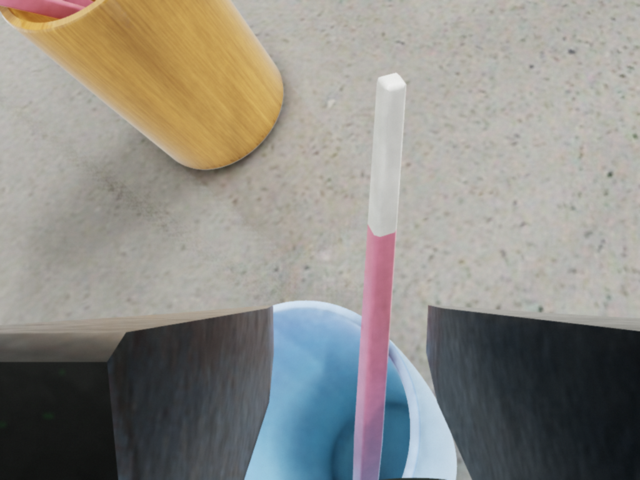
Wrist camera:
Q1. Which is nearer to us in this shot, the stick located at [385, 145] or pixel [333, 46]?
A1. I'd say the stick located at [385, 145].

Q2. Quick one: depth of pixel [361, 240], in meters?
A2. Depth: 0.341 m.

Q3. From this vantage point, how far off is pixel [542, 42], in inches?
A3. Roughly 13.6 in from the viewpoint.

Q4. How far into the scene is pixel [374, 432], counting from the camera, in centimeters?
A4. Its depth is about 23.0 cm.

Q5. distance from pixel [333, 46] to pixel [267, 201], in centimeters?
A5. Approximately 9.7 cm.

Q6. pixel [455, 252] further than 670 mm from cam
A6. nope

